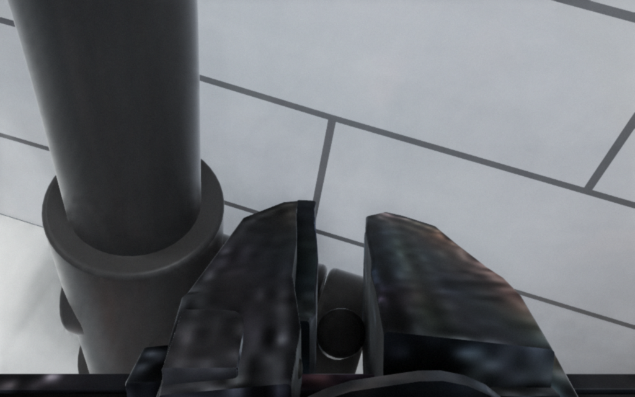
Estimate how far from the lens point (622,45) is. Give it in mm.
Roughly 107 millimeters.
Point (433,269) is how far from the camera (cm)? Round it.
9 centimeters.
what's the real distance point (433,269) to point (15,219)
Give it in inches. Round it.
About 6 inches, straight-line.
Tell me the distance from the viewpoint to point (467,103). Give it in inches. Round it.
That's 5 inches.
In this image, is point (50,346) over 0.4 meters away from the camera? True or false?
false
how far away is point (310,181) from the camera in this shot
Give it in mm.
It's about 151 millimeters away.
